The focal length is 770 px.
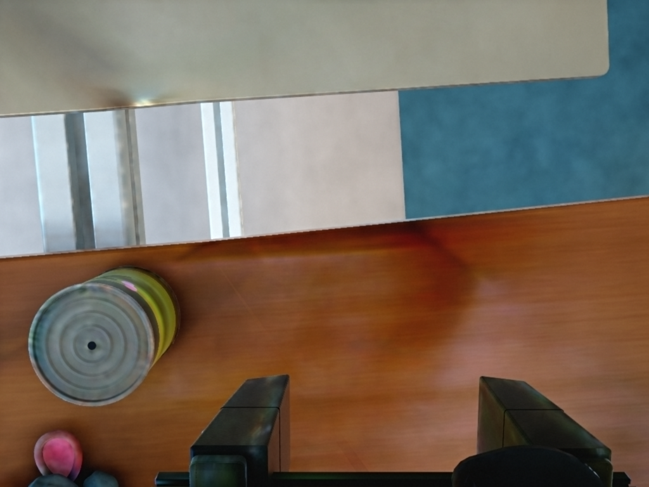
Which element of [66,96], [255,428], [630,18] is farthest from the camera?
[630,18]

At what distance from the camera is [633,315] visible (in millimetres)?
328

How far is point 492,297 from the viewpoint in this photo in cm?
32.6

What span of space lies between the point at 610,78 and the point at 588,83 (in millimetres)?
31

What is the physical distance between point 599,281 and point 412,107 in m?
0.746

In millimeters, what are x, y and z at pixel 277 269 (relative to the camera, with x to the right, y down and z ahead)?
(-20, 11, 322)

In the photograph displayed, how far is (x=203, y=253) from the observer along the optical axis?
32.1cm

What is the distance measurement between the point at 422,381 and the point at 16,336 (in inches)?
6.77

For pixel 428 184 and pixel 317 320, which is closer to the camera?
pixel 317 320

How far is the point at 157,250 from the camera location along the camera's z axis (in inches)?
12.61

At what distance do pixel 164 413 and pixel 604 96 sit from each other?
897mm

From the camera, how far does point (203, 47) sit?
235 mm

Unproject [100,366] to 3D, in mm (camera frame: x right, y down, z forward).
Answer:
(-77, 42, 265)

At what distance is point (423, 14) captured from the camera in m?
0.236

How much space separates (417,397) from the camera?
1.076 ft

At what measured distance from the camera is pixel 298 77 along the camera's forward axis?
23.7cm

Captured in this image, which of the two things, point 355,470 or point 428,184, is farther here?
point 428,184
